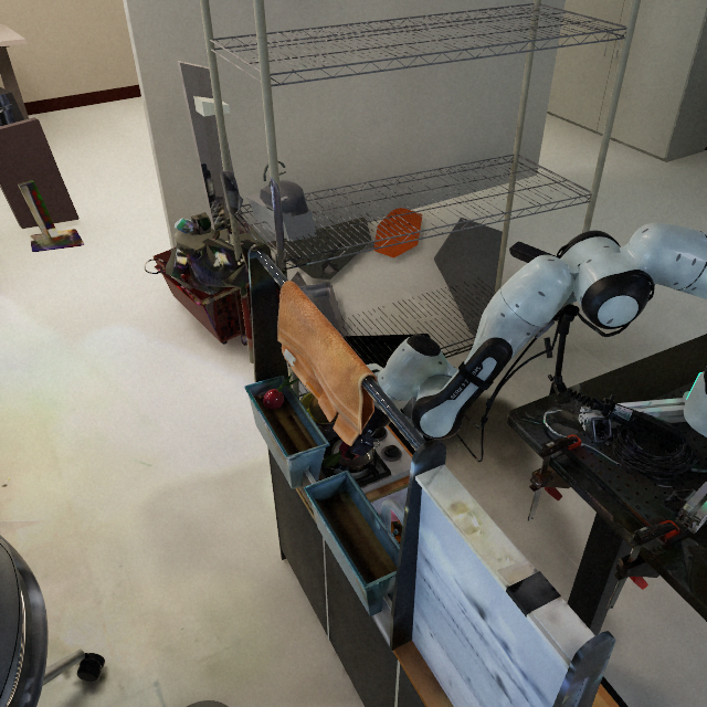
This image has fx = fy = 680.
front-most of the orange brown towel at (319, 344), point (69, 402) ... orange brown towel at (319, 344)
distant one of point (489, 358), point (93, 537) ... point (93, 537)
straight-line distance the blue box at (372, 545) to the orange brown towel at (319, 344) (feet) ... 1.3
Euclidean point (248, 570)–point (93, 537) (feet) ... 1.7
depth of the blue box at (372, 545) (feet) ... 4.3
